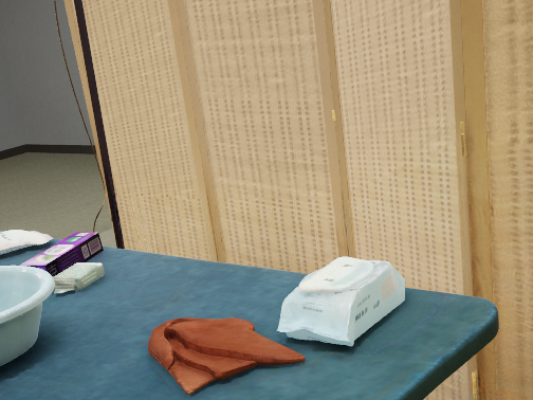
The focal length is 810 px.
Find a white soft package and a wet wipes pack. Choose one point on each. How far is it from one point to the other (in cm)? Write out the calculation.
White soft package: pixel (7, 241), depth ≈ 162.2 cm
Wet wipes pack: pixel (326, 314), depth ≈ 101.4 cm
Difference in the image plane ≈ 56.7 cm
Depth difference = 162.2 - 101.4 = 60.8 cm
Distance = √(difference in the image plane² + depth difference²) = √(56.7² + 60.8²) = 83.1 cm
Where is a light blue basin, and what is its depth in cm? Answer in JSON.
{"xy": [1, 330], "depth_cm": 106.8}
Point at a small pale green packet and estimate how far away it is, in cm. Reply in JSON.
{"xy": [86, 270], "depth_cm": 138.3}
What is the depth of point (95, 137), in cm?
255.5
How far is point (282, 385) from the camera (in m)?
0.94
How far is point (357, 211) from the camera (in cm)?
179.4
